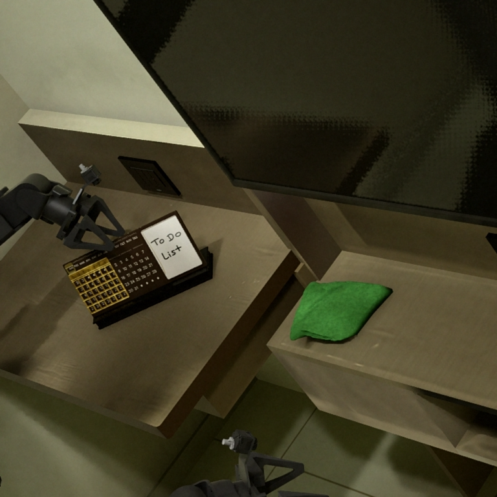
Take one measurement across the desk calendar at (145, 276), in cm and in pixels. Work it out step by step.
Real size ≈ 14.3 cm
Edges: (125, 234), (158, 302)
Apparent size = sqrt((158 - 125)^2 + (302 - 234)^2) = 76 px
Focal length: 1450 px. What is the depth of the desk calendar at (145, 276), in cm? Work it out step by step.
Distance = focal length * real size / apparent size = 1450 * 14.3 / 76 = 272.8 cm
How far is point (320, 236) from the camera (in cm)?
260.5
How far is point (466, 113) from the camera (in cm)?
179.6
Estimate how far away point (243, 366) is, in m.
2.605
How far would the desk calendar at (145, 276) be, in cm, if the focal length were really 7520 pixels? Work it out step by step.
Distance = focal length * real size / apparent size = 7520 * 14.3 / 76 = 1414.9 cm
